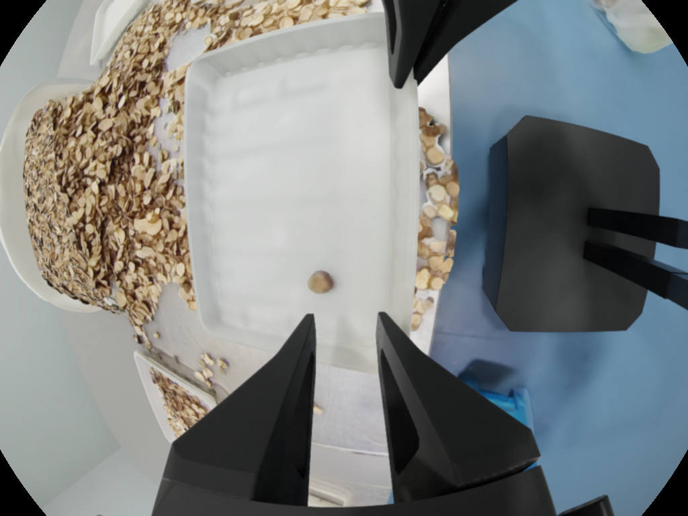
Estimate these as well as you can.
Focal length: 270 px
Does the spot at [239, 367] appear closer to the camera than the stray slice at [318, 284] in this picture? No.
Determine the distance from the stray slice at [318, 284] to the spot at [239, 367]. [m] 0.233 m.
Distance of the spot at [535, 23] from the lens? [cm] 59.3 cm.
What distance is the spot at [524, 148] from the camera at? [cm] 55.8 cm.
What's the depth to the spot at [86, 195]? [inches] 10.5 in.
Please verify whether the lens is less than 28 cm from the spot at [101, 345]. No.
